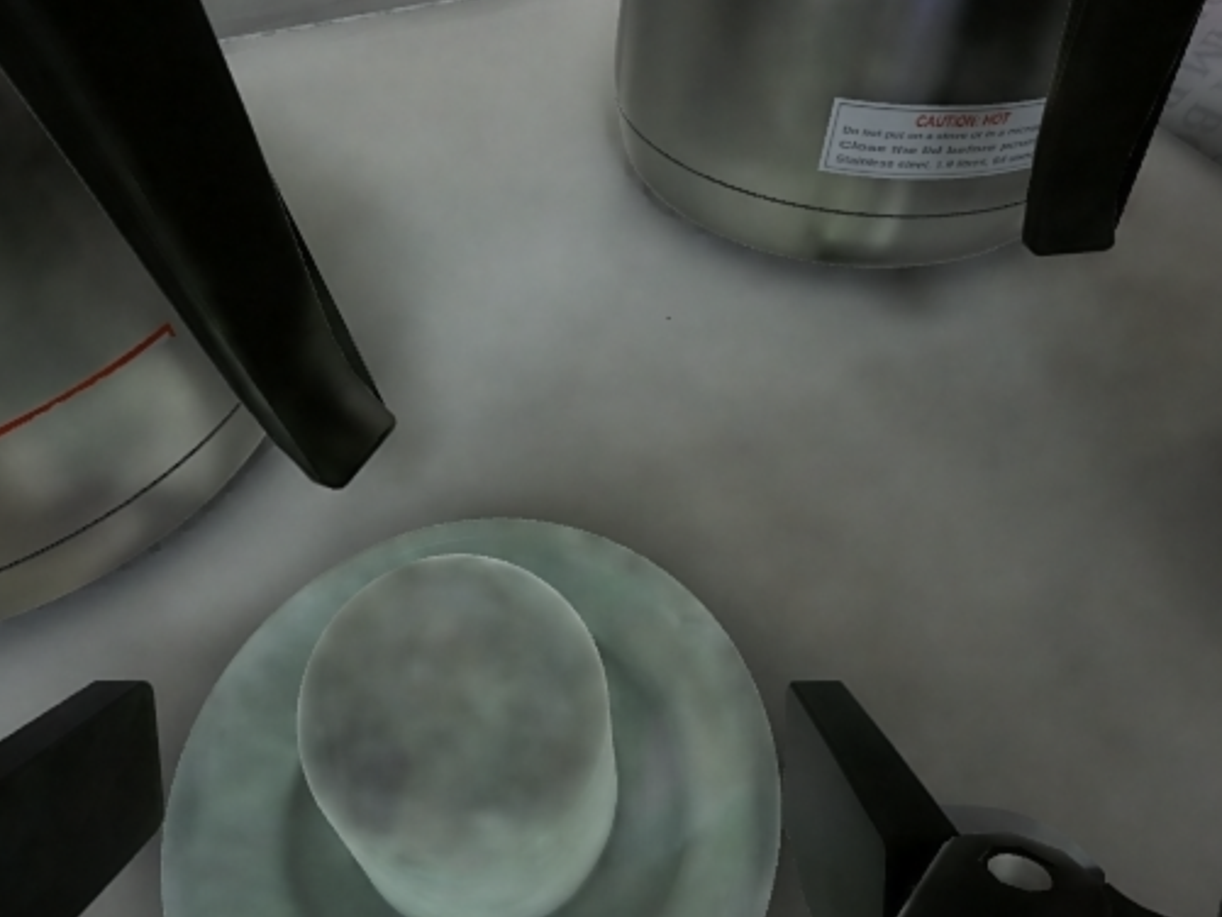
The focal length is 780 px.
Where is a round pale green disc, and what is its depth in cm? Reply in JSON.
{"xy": [581, 774], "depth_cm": 10.0}
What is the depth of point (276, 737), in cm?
14.0
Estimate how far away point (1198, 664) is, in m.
0.162
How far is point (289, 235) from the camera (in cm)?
11.9
